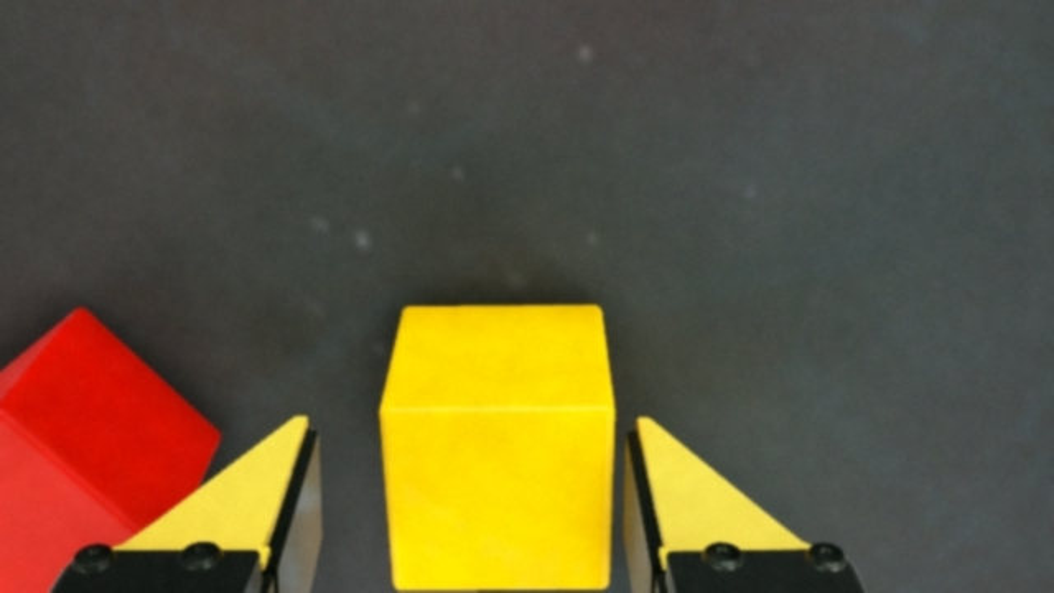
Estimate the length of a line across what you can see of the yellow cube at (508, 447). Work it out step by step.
Real size ≈ 3.0 cm
Edges: (382, 447), (614, 447)
Apparent size = 614 − 382 = 232 px
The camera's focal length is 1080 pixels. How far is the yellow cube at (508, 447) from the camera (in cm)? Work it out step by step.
Depth = focal length × real size / apparent size = 1080 × 3.0 / 232 = 14.0 cm
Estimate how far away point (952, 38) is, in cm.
14.6
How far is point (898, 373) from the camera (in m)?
0.169
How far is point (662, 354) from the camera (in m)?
0.167
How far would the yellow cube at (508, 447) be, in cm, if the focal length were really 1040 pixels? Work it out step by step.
Depth = focal length × real size / apparent size = 1040 × 3.0 / 232 = 13.4 cm
